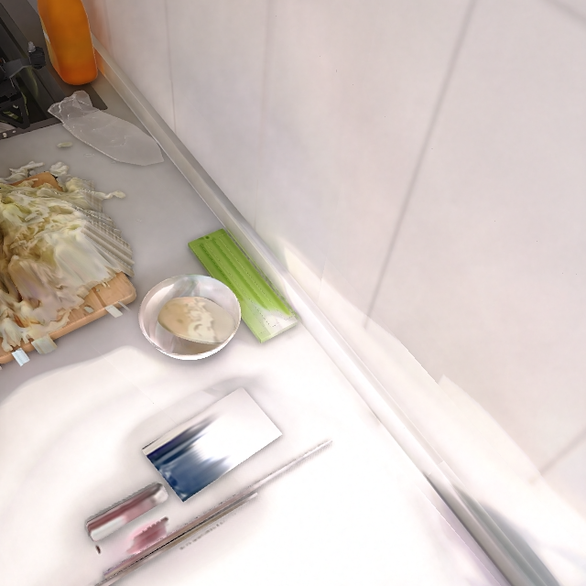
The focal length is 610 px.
**Give the depth of the flat green slab at (262, 298) relative to the camera.
a: 105.9 cm b: 73.4 cm**
a

**Verify: the clear plastic bag at (119, 147) has smaller depth from the camera than the flat rectangular slab at (212, 455).
a: No b: Yes**
a

**The long chopstick at (197, 528) and point (87, 206): which one is nearer to the camera?
a: point (87, 206) b: the long chopstick at (197, 528)**
b

**How far away does the orange soap bottle at (75, 68) sit from the point where this was shot?
a: 95.6 cm b: 134.5 cm c: 48.2 cm d: 67.9 cm**
b

